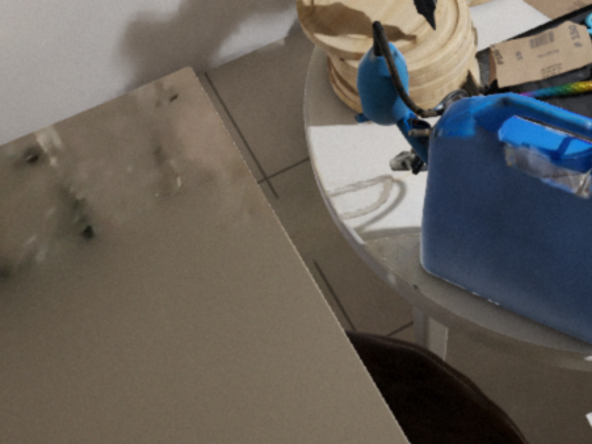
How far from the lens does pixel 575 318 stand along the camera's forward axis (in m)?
1.19

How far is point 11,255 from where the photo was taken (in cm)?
83.2

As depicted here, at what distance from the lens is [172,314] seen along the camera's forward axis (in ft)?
2.57

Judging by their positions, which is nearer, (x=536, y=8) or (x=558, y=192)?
(x=558, y=192)

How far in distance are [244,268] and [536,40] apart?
29.59 inches

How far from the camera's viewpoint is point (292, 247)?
2.619 feet

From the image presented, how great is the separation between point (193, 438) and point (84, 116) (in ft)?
1.03

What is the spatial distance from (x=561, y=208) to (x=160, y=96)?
41.9 centimetres

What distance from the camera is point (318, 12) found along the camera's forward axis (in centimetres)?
137.7

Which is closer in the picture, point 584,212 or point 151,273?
point 151,273

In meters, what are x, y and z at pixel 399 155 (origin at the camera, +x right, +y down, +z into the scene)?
(0.128, -0.082, 1.261)

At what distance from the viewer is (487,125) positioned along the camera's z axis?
1016 mm

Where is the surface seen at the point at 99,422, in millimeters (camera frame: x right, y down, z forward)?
(-139, 142, 748)

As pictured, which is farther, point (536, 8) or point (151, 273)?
point (536, 8)

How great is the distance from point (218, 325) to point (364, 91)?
1.267ft

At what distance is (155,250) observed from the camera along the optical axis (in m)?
0.81

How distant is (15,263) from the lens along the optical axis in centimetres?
82.7
